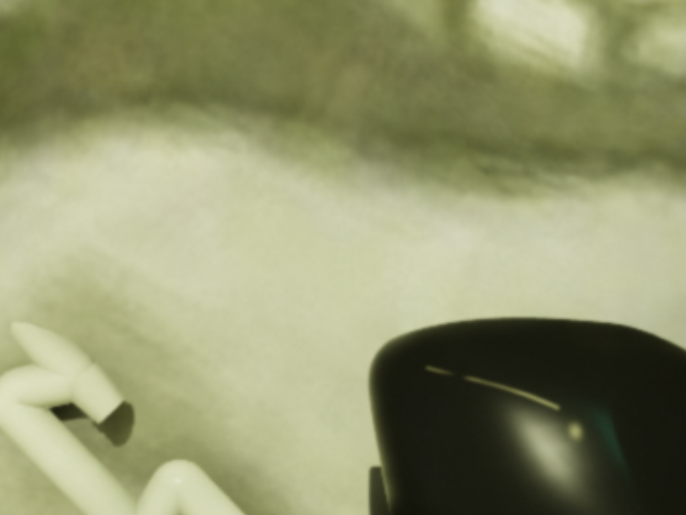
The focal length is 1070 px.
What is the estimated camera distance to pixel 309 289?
193 mm

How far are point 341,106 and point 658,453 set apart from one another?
0.292 feet

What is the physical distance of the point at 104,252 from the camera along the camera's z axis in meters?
0.178

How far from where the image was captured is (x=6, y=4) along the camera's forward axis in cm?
19.9

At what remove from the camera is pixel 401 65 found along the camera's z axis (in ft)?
0.662

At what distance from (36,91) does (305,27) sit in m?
0.048

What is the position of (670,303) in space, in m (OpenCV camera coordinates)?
(0.059, 0.008, 0.189)

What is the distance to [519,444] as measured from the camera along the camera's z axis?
131mm

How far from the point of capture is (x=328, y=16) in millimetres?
193

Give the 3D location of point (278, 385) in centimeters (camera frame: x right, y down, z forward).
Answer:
(-1.1, 2.3, 19.6)

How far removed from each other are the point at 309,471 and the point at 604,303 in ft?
0.204

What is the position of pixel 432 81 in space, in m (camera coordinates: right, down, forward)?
(0.017, -0.034, 0.205)

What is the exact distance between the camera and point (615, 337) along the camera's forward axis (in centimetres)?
14.2

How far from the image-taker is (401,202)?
19.3 cm

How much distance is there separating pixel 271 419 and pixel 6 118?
7.0 centimetres

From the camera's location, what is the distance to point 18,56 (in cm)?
19.4

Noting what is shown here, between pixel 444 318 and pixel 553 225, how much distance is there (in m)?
0.027

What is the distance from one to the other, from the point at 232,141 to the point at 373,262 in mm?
34
